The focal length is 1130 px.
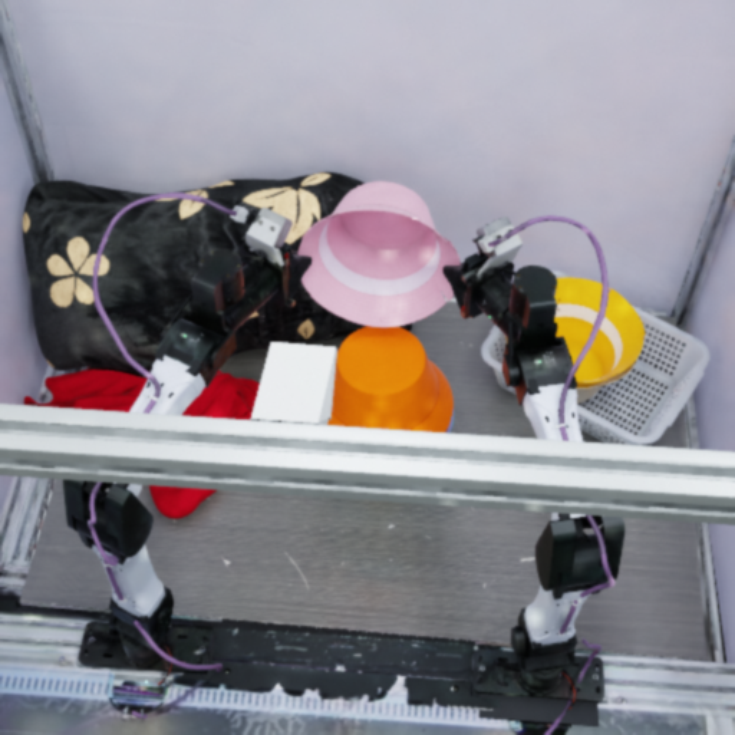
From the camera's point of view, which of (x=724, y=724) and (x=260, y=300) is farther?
(x=724, y=724)

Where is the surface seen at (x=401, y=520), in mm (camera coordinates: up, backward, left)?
(-259, -1914, -57)

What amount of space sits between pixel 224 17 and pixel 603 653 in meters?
1.161

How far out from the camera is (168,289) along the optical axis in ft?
6.335

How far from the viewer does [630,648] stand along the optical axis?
1.779 m

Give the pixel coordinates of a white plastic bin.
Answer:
(649, 429)

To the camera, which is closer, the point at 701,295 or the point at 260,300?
the point at 260,300

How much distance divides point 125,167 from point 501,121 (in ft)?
2.226

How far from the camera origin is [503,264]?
155.3cm

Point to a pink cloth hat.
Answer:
(358, 279)

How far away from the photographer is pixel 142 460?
0.814 m

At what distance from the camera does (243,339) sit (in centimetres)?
206.4

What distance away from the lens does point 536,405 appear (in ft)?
4.746

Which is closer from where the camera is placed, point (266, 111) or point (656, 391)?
point (266, 111)

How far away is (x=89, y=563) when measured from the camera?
6.105 ft

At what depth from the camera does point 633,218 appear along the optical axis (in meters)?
2.047

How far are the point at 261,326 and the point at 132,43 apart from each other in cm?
52.5

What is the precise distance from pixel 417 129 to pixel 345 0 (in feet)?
0.903

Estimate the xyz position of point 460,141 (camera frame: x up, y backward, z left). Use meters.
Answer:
(0.386, -1.931, -0.158)
